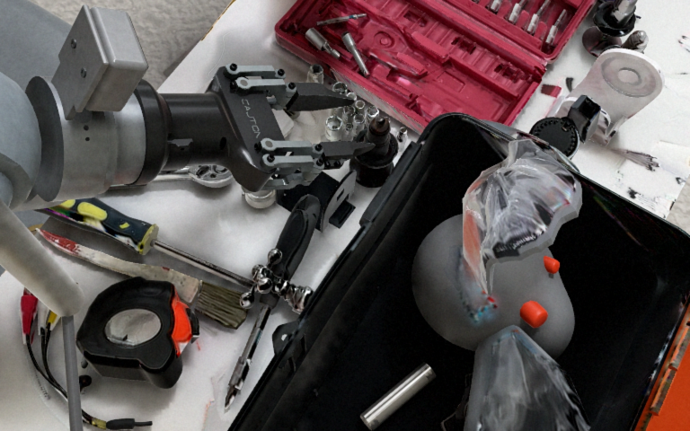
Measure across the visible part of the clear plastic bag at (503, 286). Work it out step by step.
Actual span ≈ 11.1 cm
Edges: (412, 290), (563, 284)
Span in pixels = √((563 − 412)² + (290 − 284)²) = 151 px
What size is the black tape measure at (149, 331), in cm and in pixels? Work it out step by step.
Actual span ≈ 8.7 cm
Edges: (84, 318), (195, 341)
Span in pixels = √((195 − 84)² + (341 − 318)²) = 113 px
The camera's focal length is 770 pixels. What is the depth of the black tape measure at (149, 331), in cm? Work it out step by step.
Distance = focal length × actual span / span in pixels = 770 × 8.7 / 113 = 59.3 cm
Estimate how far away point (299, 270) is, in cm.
66.0
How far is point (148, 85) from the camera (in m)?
0.477
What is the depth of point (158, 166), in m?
0.478
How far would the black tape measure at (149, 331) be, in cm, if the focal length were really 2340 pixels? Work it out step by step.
Distance = focal length × actual span / span in pixels = 2340 × 8.7 / 113 = 180.2 cm
